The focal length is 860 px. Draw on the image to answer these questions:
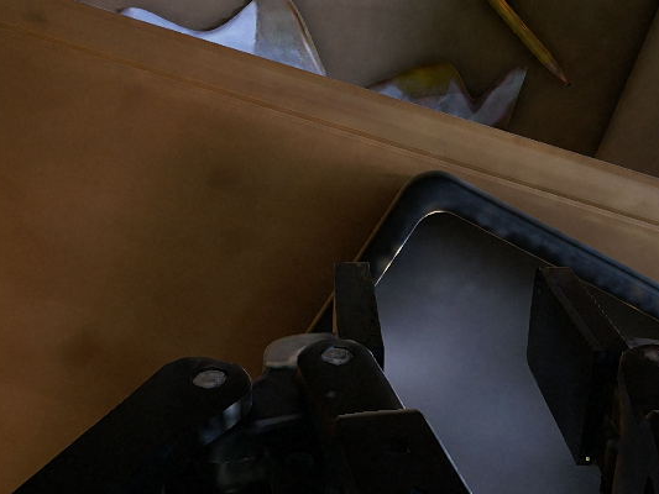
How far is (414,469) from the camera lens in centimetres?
9.2

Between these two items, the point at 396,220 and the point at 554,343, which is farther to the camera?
the point at 396,220

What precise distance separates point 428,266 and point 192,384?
6.73 inches

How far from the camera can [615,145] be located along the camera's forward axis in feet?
1.30

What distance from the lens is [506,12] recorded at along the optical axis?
393 mm

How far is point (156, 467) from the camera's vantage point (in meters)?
0.10

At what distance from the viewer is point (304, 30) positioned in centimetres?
40.4

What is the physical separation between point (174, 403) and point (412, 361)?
0.19 meters

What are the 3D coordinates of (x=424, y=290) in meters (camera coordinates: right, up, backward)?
(0.031, -0.014, -0.283)

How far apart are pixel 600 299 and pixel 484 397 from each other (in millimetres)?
52

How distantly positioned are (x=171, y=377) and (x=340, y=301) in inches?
1.54

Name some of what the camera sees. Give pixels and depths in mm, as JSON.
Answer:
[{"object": "yellow pencil", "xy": [548, 59], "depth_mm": 399}]

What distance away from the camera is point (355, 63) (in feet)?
1.36

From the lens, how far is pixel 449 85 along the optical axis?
16.04 inches

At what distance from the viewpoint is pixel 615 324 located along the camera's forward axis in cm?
28.2

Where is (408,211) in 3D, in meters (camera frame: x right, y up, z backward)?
(0.021, 0.009, -0.222)

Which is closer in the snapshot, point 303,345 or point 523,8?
point 303,345

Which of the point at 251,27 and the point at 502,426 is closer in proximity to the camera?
the point at 502,426
